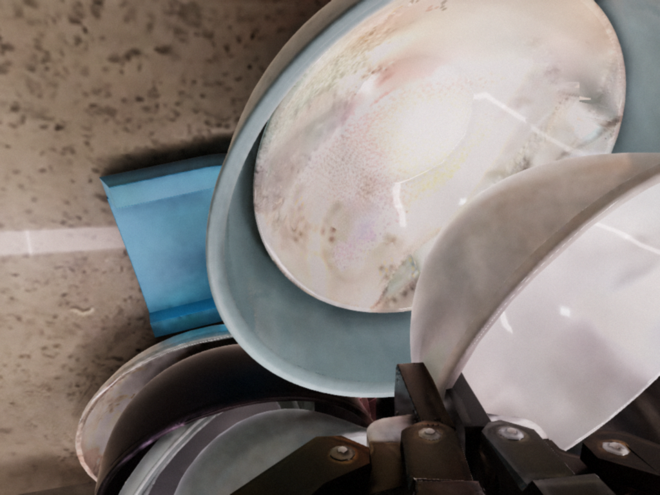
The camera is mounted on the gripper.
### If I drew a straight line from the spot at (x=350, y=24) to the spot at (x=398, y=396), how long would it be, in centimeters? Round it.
The direct distance between the spot at (x=350, y=24) and the spot at (x=398, y=396) works out to 11 cm.

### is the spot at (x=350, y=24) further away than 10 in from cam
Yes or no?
No.

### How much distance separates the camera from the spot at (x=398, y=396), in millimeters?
Looking through the camera, the spot at (x=398, y=396) is about 161 mm away.

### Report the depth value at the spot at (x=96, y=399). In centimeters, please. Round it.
In camera coordinates, the spot at (x=96, y=399) has a depth of 33 cm.

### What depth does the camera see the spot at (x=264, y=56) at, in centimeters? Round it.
In camera coordinates, the spot at (x=264, y=56) has a depth of 27 cm.

